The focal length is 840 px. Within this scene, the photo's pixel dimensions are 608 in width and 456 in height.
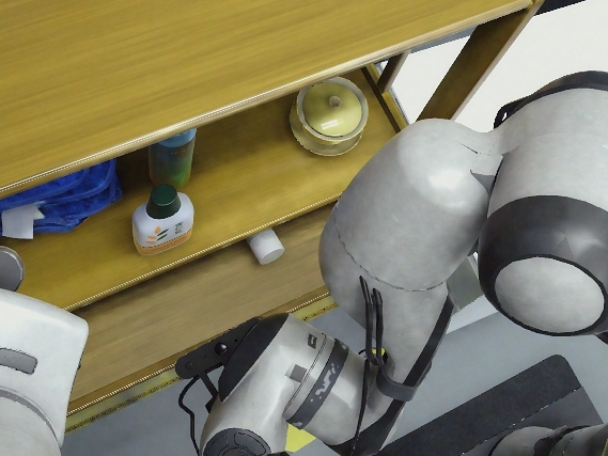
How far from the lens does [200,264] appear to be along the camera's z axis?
4.081 ft

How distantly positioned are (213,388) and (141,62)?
0.425 metres

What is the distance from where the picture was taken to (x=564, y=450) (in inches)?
35.25

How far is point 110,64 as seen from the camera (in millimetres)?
718

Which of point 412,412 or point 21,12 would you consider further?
point 412,412

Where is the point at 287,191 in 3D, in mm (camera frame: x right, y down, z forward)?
(-22, -50, 1155)

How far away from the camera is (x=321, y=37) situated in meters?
0.761

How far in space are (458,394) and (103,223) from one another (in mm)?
1086

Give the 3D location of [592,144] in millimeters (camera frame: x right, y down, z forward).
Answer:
(188, -54, 543)

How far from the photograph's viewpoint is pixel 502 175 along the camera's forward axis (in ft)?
1.871

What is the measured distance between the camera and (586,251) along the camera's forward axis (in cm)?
49.5

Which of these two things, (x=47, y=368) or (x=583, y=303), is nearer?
(x=47, y=368)

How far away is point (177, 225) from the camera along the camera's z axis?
102.4 cm

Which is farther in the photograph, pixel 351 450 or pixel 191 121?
pixel 351 450

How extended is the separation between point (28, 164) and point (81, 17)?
0.467ft

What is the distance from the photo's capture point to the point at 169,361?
1.065 metres

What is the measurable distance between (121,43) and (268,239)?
1.762 ft
